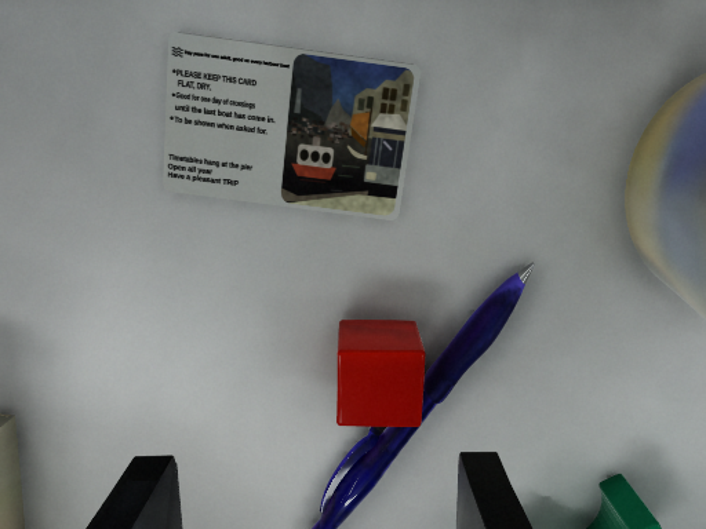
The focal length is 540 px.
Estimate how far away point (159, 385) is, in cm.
21.6
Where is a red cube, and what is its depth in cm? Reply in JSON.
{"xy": [378, 394], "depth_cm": 18.2}
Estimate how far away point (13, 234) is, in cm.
20.0
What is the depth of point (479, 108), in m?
0.187
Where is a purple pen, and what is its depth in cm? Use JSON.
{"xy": [356, 469], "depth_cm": 21.6}
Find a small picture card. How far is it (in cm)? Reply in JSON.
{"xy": [338, 149], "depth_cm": 18.9}
